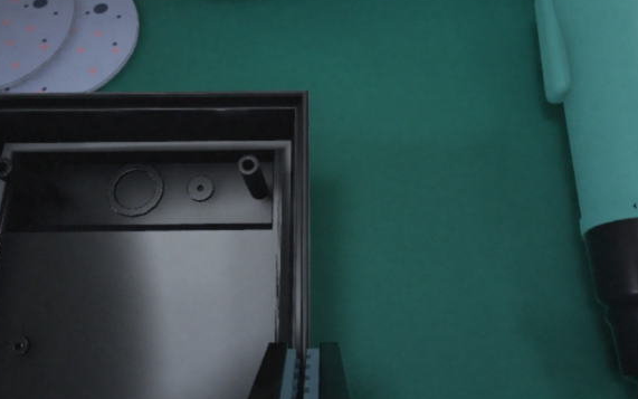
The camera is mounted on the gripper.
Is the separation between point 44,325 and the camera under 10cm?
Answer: no
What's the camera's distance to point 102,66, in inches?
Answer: 8.5in
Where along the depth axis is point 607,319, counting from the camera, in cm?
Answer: 15.2cm
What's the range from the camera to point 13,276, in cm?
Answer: 14.5cm
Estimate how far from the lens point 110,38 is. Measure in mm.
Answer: 222mm
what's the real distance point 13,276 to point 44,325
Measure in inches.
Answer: 0.8in
